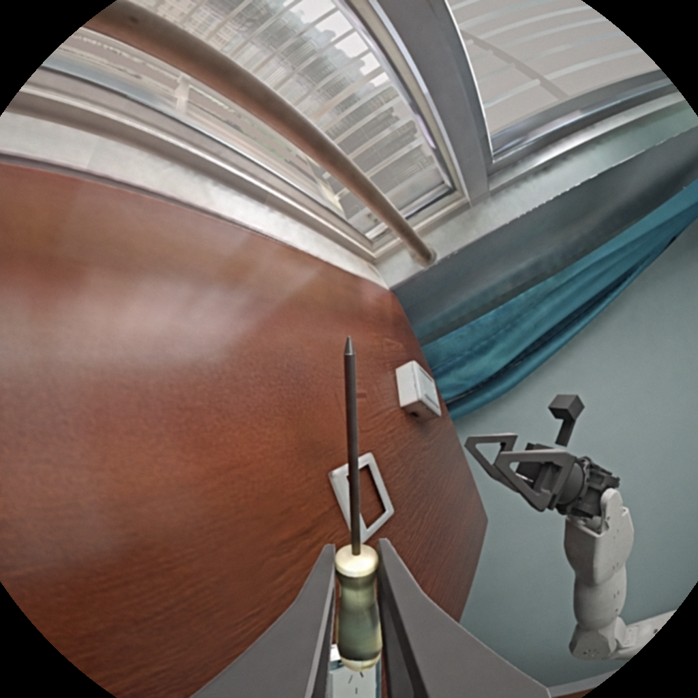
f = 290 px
[request] In terms of distance to the camera, which is greater: the white switch box at 427,401 or the long rail at 235,86?
[reply] The white switch box.
[request] Quick one: how much further out is pixel 287,476 than pixel 54,377, in m?
[reply] Roughly 0.124 m.
[request] Which one's further back, pixel 137,496 or pixel 460,320?
[reply] Pixel 460,320.
[request] Which object lies further away from the lens, pixel 315,651 or pixel 260,489?
[reply] Pixel 260,489.
